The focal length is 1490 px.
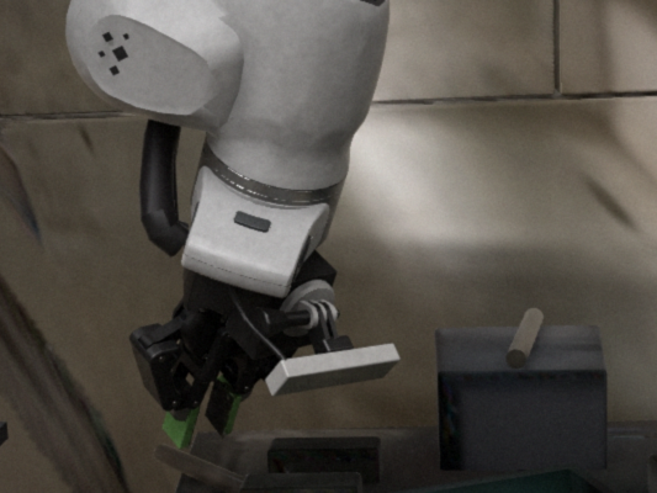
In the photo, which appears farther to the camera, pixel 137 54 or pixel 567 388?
pixel 567 388

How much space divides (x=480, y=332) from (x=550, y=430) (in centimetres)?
11.6

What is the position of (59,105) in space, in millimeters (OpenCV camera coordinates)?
(-229, -120, 1272)

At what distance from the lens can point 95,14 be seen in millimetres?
827

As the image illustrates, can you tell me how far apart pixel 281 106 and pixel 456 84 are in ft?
1.485

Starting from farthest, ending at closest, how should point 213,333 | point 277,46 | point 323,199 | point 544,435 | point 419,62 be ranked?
point 419,62 → point 544,435 → point 213,333 → point 323,199 → point 277,46

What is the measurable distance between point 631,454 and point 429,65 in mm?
385

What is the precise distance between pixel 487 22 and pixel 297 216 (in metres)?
0.442

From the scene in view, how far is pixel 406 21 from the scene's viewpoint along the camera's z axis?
4.089ft

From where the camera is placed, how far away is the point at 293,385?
2.806ft

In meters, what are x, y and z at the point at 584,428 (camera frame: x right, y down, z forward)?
(0.172, 0.122, 1.008)

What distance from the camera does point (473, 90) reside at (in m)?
1.257

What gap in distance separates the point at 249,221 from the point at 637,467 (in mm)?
344

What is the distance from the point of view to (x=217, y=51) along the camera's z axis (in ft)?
2.681

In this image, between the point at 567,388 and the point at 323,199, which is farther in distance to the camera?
the point at 567,388

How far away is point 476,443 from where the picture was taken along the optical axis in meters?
1.017

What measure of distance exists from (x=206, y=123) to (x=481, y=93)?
0.461 m

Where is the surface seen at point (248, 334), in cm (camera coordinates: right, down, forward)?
(-4.9, 5.3, 90.4)

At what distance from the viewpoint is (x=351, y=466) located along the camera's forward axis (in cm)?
100.1

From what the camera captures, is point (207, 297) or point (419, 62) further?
point (419, 62)

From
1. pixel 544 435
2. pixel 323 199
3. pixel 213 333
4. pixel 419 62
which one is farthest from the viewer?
pixel 419 62

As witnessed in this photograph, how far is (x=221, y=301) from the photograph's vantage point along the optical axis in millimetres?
912

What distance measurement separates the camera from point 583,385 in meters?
1.001
